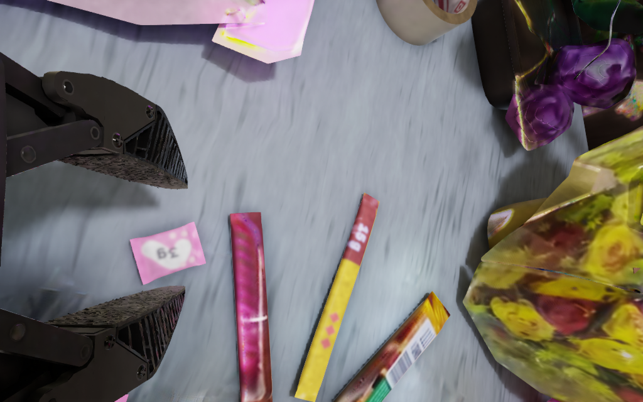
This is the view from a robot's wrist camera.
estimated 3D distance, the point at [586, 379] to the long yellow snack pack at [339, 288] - 23 centimeters
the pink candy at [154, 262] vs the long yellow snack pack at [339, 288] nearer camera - the pink candy
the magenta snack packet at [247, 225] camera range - 26 centimeters
